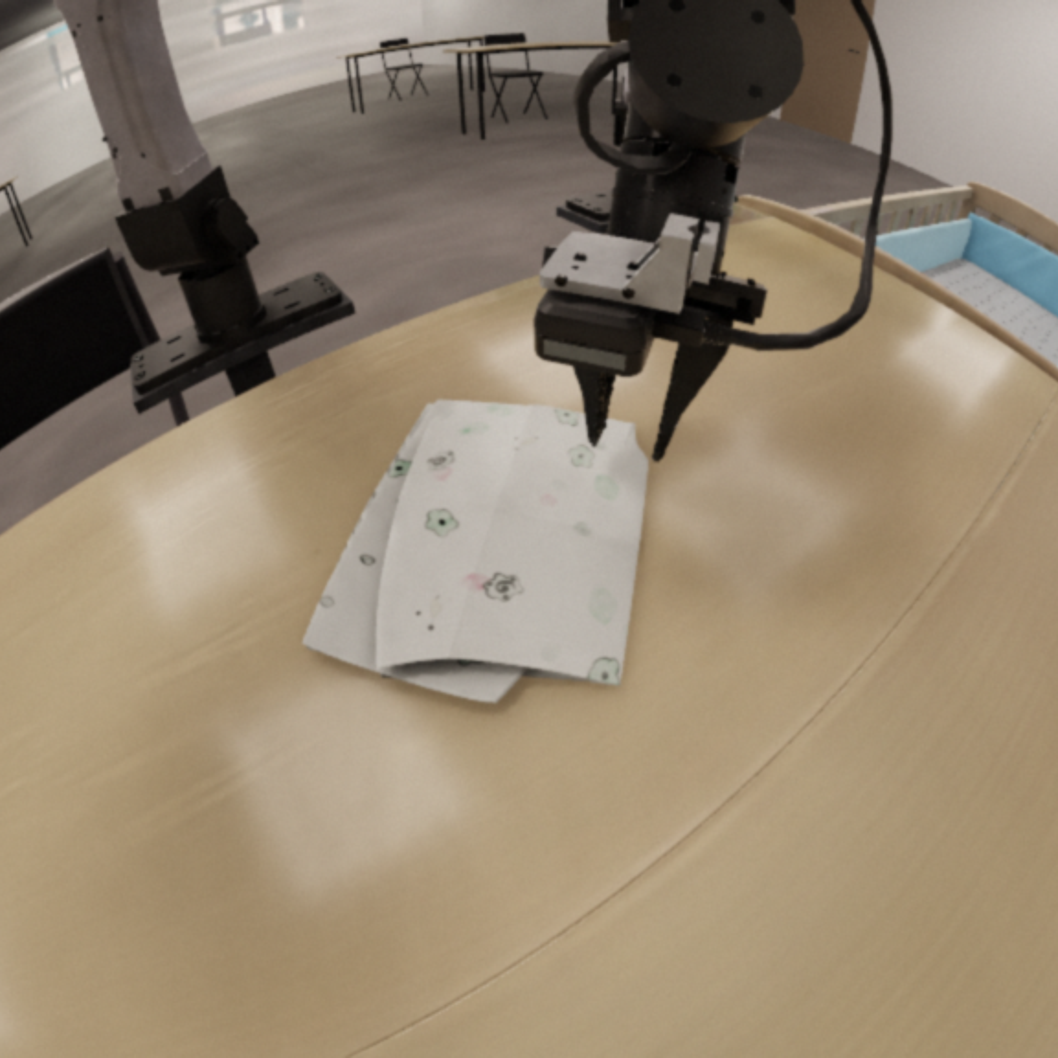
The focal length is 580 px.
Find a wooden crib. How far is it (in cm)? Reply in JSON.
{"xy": [899, 202], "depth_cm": 90.0}
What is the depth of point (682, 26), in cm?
13.2
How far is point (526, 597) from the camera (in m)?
0.263
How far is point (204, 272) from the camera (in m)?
0.377
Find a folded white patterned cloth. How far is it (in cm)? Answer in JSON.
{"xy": [474, 520], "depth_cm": 28.4}
